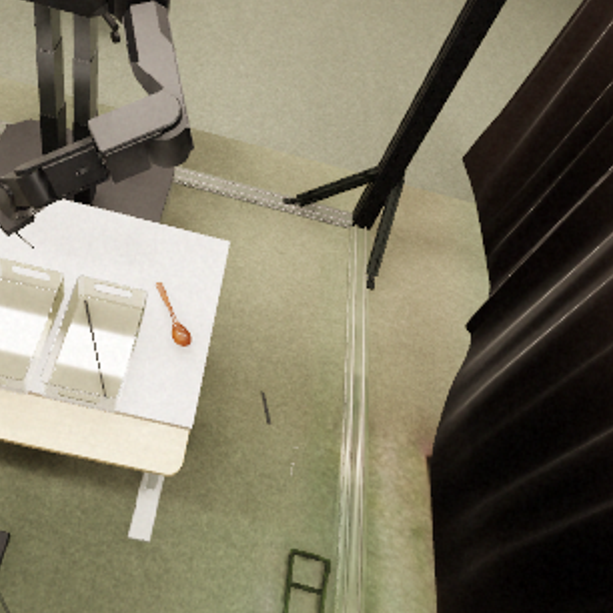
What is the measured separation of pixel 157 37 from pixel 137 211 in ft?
2.894

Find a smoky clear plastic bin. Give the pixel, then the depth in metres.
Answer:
[113, 319], 1.260 metres

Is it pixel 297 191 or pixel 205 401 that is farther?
pixel 297 191

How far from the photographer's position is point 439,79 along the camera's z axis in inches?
78.03

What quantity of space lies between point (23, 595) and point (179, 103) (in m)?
1.289

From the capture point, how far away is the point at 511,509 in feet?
5.148

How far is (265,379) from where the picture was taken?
203.1 cm

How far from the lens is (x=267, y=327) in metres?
2.145

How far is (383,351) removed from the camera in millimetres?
2252

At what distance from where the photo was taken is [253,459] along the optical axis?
1868 mm

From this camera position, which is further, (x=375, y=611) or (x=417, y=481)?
(x=417, y=481)

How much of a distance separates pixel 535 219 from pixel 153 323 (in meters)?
1.647

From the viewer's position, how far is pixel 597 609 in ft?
4.141

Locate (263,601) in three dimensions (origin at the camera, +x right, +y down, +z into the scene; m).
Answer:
(-0.132, 0.804, 1.664)

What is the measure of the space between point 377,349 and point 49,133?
4.396 ft

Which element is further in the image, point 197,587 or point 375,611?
point 375,611

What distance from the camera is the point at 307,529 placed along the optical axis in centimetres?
181.1

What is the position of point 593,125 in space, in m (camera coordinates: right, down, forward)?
(0.969, -0.636, 2.219)
